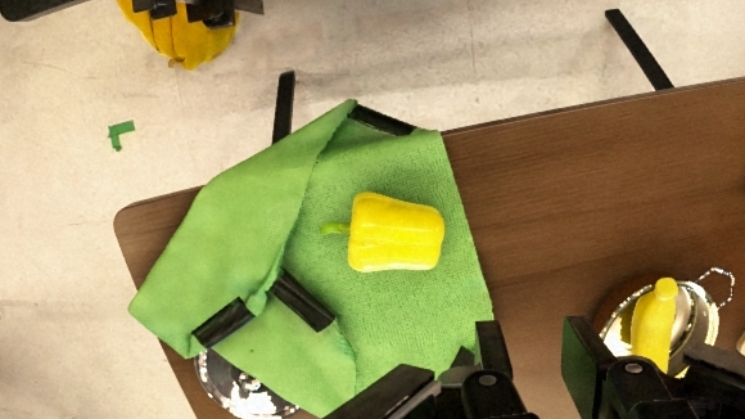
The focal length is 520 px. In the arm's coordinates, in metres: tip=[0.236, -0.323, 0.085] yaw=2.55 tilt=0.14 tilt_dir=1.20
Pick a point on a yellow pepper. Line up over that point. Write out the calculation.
Yellow pepper: pixel (419, 233)
Spot straight below the gripper: (471, 190)
Error right in the picture ≈ -0.034 m
Error up in the picture ≈ -0.012 m
Picture right, in the arm's axes = (cos(yaw), sin(yaw)) = (cos(2.55), sin(2.55)) = (-0.830, 0.558)
Picture up, in the arm's axes = (-sin(yaw), cos(yaw)) = (-0.558, -0.830)
Move = error right × picture right + error up × picture up = -0.034 × (-0.830, 0.558) + (-0.012) × (-0.558, -0.830) = (0.035, -0.009) m
Target = tip + move = (0.236, -0.323) + (0.035, -0.009) = (0.271, -0.332) m
Distance to move = √(0.035² + (-0.009)²) = 0.036 m
Lined up before moving (within 0.02 m)? 0.036 ≥ 0.02, so no
